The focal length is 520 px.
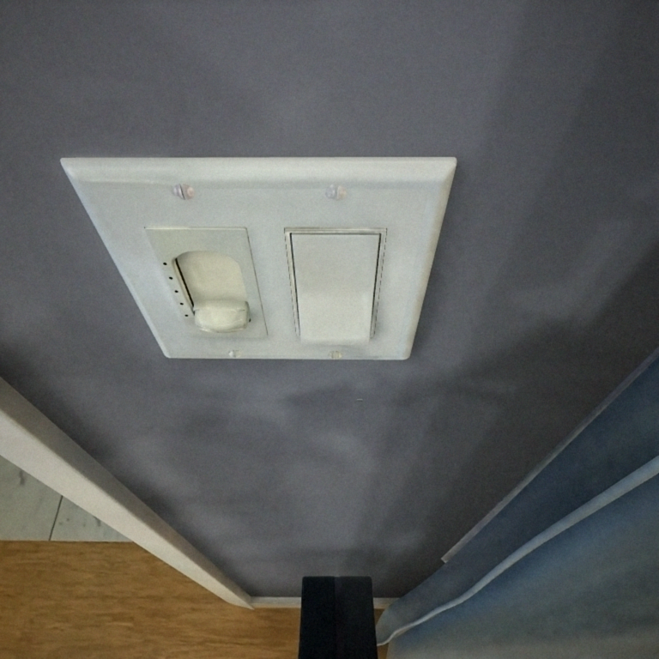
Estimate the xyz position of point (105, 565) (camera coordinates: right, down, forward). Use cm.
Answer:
(-52.2, 55.0, 122.4)

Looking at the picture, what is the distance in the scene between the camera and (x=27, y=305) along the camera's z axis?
21.7 centimetres

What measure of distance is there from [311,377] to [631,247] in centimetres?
15.2

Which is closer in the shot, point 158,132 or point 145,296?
point 158,132

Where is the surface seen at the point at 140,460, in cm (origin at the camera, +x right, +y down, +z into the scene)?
(-13.7, 9.4, 37.8)

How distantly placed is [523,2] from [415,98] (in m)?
0.03

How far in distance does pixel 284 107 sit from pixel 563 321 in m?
0.15

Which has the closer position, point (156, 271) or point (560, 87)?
point (560, 87)

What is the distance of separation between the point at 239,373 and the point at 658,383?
18.0 cm

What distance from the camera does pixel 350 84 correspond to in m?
0.13

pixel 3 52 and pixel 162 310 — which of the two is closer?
pixel 3 52

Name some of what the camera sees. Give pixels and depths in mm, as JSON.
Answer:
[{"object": "rocker switch", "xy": [324, 314], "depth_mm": 207}, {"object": "slider switch", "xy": [233, 321], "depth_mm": 206}]

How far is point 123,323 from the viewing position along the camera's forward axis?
8.96 inches

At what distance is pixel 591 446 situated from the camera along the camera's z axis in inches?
8.90

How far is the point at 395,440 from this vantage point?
1.122ft

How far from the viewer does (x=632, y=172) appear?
6.15 inches

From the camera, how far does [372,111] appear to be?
14.0cm

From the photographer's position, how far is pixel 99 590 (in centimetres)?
119.5
